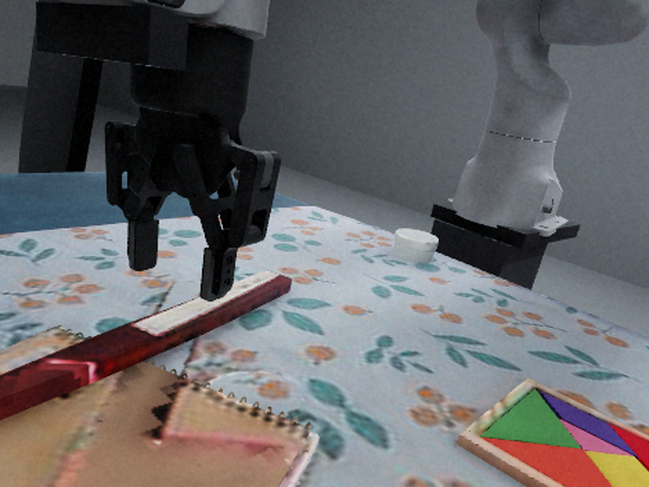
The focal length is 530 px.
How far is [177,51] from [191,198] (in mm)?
95

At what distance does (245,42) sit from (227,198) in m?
0.095

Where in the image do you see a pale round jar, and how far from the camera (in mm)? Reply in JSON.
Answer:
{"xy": [425, 248], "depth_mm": 685}

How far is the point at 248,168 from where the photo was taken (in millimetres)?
310

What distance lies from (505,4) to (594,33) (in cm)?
13.5

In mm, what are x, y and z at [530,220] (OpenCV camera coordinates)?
(323, -34, 878)

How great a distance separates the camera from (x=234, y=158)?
32.3 centimetres

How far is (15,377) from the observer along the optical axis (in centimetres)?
27.8

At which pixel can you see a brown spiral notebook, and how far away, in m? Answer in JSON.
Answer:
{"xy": [157, 480], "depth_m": 0.251}

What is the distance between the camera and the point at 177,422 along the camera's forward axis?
0.296 m

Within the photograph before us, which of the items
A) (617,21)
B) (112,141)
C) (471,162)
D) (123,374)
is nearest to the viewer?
(123,374)

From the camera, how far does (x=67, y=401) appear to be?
0.293 metres

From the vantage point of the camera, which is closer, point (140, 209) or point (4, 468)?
point (4, 468)

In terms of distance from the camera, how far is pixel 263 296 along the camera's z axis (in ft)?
1.577

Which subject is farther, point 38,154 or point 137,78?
point 38,154

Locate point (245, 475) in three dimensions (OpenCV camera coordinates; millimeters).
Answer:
(-42, 122, 268)

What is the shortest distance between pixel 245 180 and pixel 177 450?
6.22 inches

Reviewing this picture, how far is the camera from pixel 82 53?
270 mm

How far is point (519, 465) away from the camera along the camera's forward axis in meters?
0.325
